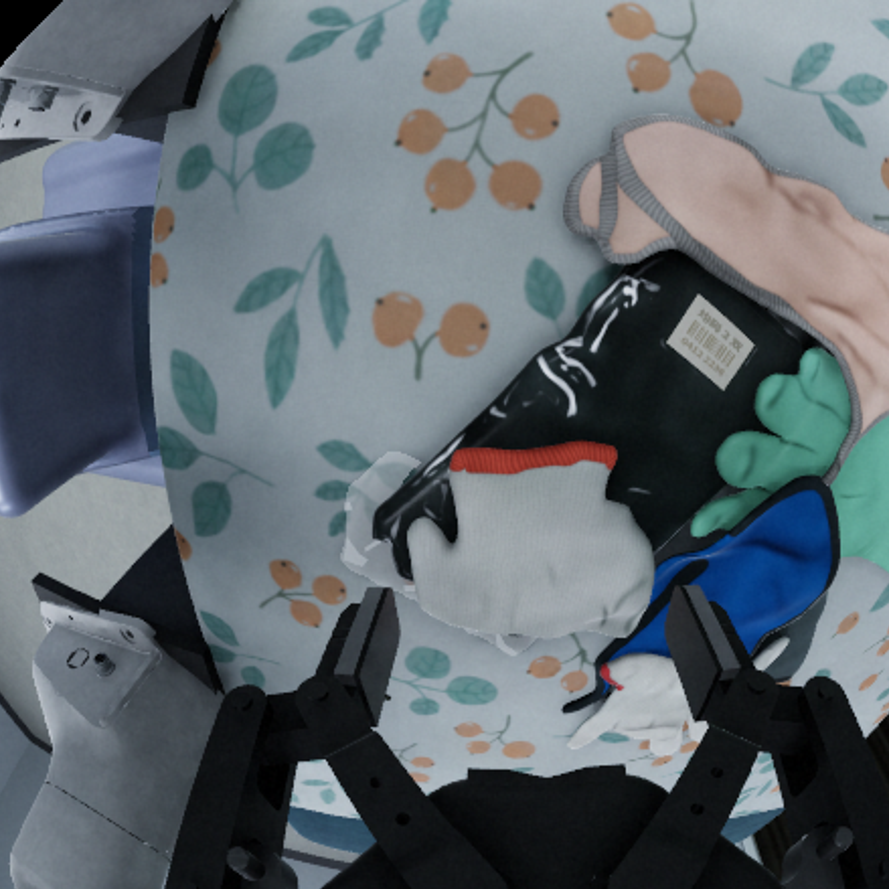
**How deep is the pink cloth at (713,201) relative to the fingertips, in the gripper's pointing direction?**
74 mm

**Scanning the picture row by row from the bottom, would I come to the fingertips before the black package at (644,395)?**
Yes

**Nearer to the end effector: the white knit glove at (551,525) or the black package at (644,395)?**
The white knit glove

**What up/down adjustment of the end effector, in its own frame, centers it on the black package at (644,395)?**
Up: 48 mm

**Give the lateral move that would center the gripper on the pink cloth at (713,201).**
Right: 75 mm

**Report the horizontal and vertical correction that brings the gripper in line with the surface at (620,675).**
Right: 60 mm and down: 125 mm

